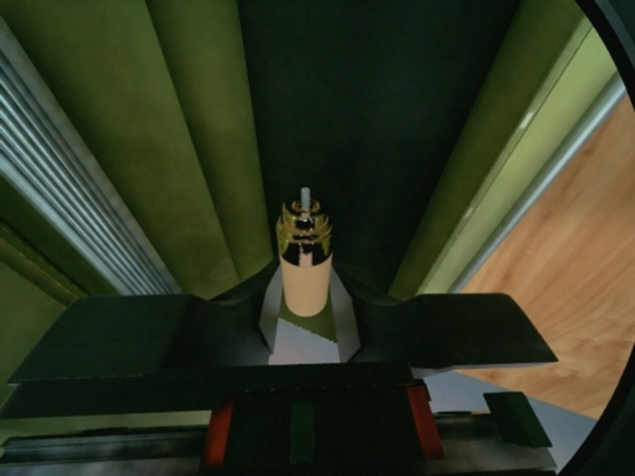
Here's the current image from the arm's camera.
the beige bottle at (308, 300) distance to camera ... 143 mm
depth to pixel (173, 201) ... 86 mm
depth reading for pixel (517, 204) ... 63 mm
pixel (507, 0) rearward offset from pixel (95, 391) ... 44 mm
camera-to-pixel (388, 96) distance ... 100 mm
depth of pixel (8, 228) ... 49 mm
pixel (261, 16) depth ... 100 mm
